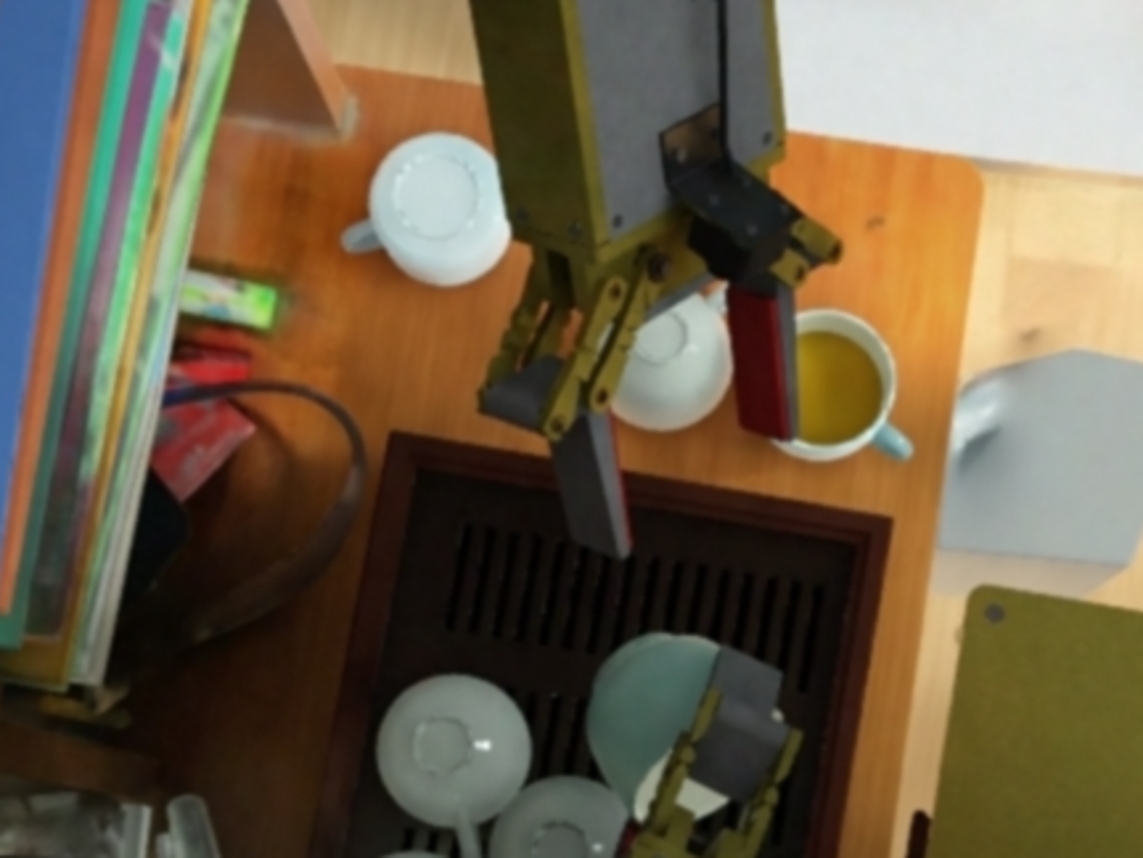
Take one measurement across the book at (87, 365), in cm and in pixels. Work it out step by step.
True size ≈ 20.3 cm
Endpoints: (44, 585), (159, 3)
Size in pixels = √((159 - 44)² + (585 - 3)²) = 593 px
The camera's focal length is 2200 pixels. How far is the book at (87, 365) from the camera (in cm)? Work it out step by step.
Depth = focal length · true size / size in pixels = 2200 · 20.3 / 593 = 75.3 cm
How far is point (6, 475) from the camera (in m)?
0.707
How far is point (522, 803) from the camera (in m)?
0.907
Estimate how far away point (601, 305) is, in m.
0.682
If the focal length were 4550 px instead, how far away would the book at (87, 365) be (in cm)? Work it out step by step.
Depth = focal length · true size / size in pixels = 4550 · 20.3 / 593 = 155.8 cm
